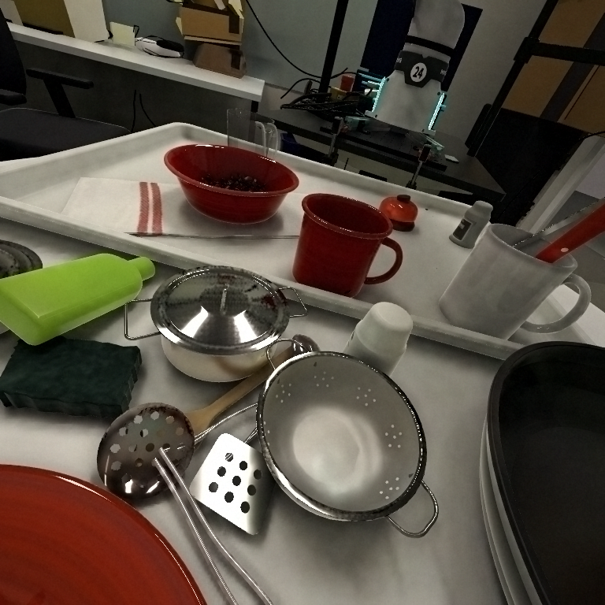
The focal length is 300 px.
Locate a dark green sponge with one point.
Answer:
(88, 380)

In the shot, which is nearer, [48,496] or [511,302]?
[48,496]

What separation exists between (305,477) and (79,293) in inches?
7.38

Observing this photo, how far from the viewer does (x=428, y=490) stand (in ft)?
0.489

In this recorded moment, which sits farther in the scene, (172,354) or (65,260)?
(65,260)

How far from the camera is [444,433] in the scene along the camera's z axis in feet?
0.737

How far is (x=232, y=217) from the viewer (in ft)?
1.180

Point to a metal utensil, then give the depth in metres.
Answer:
[233, 512], 0.151 metres

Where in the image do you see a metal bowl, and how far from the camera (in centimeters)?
[311, 417], 20.1 centimeters

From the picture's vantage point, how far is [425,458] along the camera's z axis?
0.159 metres

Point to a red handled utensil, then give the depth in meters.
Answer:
(562,223), 0.283 meters

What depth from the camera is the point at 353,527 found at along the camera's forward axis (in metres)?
0.165

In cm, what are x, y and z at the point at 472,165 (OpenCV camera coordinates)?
(47.5, -38.2, 84.1)

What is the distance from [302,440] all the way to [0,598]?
0.139 metres

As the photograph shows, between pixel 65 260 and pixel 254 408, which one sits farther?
pixel 65 260

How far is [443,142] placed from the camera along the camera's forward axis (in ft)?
3.716

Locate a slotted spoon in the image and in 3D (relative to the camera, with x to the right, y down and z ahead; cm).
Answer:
[105, 462], at (-10.0, 8.1, 15.3)

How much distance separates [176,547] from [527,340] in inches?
14.65

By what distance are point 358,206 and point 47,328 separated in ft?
0.926

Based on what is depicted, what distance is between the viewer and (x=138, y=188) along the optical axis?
0.396m

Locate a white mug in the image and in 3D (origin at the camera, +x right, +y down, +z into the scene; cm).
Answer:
(480, 306), at (17.6, 0.4, 29.7)

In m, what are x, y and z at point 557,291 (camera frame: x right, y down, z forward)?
(0.399, -0.018, 0.470)

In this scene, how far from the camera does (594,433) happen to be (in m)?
0.251
